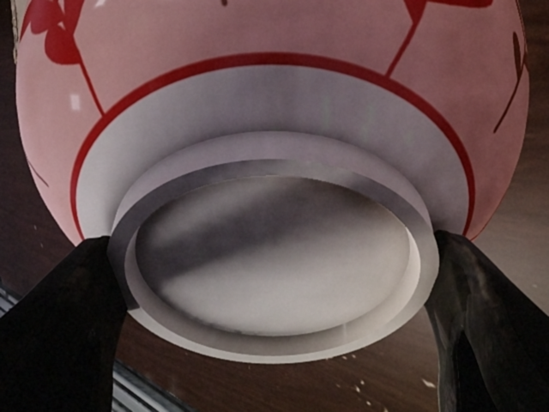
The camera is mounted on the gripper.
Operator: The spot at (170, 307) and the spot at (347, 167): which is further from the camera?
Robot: The spot at (170, 307).
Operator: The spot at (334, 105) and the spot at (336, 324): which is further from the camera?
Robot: The spot at (336, 324).
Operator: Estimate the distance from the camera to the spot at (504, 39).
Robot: Approx. 0.092 meters.
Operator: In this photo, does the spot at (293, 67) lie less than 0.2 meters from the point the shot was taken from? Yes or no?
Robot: Yes.
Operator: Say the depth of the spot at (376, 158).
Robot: Approx. 0.082 meters.
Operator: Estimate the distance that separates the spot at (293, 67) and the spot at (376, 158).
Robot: Approx. 0.018 meters.
